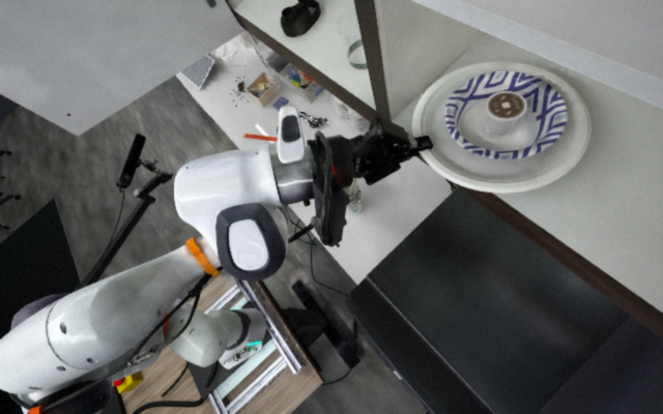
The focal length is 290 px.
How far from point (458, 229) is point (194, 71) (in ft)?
6.067

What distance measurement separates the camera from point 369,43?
39.9 cm

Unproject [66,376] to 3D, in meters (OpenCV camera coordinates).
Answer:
(-0.338, 0.216, 0.371)

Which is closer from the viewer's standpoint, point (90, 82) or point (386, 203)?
point (90, 82)

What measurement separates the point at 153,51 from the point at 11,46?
28.0 centimetres

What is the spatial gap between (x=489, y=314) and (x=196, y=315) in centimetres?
70.4

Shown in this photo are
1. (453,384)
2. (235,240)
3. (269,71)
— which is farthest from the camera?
(269,71)

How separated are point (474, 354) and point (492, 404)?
0.080 metres

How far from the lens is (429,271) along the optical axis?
2.030 ft

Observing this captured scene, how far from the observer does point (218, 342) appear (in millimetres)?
734

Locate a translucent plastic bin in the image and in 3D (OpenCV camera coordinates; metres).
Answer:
[308,92], at (-0.112, -0.551, 1.399)

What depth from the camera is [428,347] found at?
22.52 inches

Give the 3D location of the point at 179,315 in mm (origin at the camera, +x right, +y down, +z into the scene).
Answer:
(-399, 285, 764)

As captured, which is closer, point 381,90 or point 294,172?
point 294,172

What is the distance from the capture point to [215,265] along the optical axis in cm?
49.1

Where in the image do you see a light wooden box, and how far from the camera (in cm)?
[263,77], 159.0 cm

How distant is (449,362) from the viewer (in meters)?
0.551

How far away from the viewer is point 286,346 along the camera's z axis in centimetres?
104.0

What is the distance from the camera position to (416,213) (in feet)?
3.701

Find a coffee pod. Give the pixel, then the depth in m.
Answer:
(497, 123), 0.394 m
